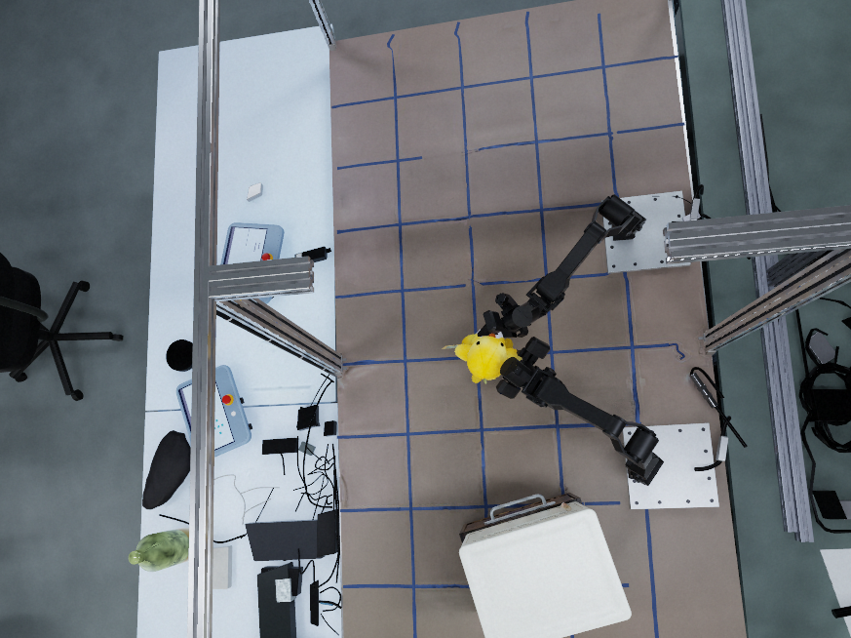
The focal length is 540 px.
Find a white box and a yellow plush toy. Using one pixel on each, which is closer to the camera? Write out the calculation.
White box: pixel (548, 578), depth ≈ 123.7 cm
Yellow plush toy: pixel (487, 366), depth ≈ 147.0 cm
Compare the depths: 123.7 < 147.0
Answer: white box
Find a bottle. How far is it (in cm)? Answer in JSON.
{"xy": [163, 546], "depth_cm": 173.3}
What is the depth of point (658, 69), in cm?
180.4
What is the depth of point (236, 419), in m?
1.915
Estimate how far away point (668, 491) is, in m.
1.617
